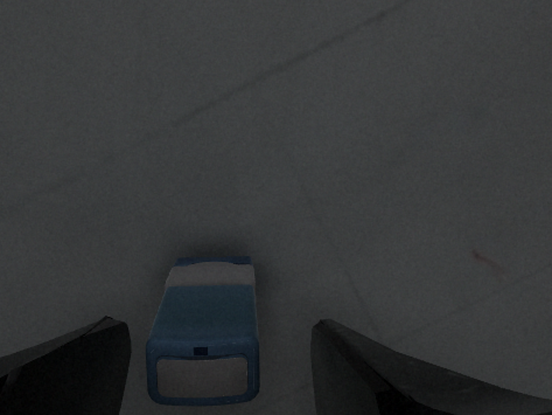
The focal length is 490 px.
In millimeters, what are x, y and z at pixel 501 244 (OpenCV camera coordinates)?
(69, 11, 155)

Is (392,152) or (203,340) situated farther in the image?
(392,152)

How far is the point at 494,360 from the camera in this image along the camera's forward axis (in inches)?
6.40

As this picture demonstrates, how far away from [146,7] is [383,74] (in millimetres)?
71

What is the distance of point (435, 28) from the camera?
141 millimetres

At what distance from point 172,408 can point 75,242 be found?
0.201ft

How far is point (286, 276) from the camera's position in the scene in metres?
0.152

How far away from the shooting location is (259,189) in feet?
0.479

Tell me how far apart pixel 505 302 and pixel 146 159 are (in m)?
0.120

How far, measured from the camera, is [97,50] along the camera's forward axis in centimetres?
13.5

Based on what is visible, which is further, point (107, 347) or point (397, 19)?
point (397, 19)

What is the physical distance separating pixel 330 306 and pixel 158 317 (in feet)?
0.215

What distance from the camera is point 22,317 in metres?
0.148

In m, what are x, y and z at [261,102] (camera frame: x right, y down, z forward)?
(-0.004, -0.031, 0.141)

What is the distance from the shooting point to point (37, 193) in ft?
0.462

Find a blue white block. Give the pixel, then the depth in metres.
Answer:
(236, 258), 0.145 metres

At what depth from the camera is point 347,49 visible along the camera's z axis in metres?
0.140

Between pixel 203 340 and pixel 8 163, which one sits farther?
pixel 8 163
